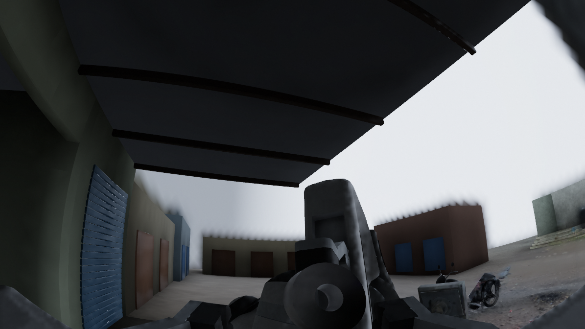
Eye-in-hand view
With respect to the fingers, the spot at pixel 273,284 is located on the left.
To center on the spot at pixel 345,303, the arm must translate right.
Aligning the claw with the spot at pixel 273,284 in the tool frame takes 0.04 metres to the left and 0.07 metres down.
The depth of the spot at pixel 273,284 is 0.27 metres.
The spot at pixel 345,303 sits 0.08 metres from the camera.
